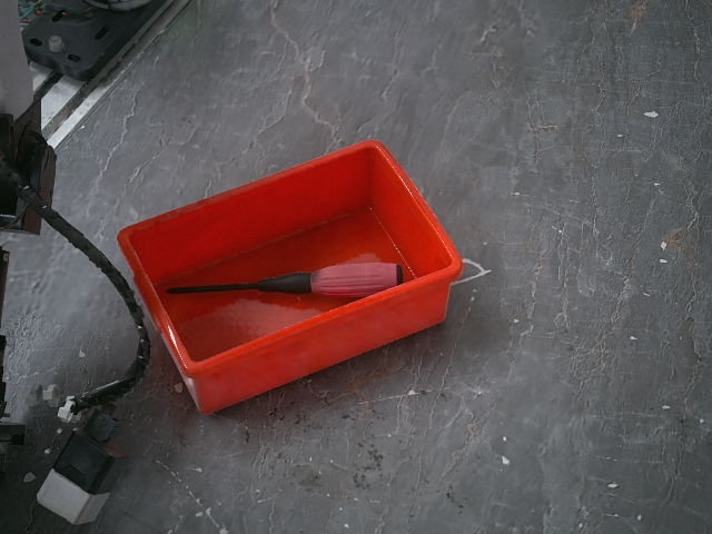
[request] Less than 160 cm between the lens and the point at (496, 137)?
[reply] yep
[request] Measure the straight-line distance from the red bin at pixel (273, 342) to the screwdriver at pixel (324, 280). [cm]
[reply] ~9.7 cm
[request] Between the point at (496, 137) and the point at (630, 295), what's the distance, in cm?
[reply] ~17.4 cm
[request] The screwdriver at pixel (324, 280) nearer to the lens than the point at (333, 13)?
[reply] yep
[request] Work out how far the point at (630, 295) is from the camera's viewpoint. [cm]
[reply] ~108.6 cm
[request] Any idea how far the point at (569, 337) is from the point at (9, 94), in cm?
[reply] ~40.8 cm
